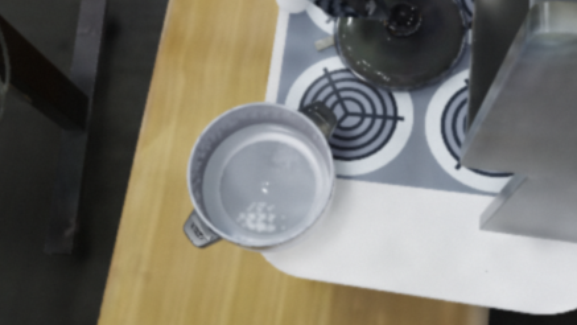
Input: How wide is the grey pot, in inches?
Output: approximately 4.9 inches
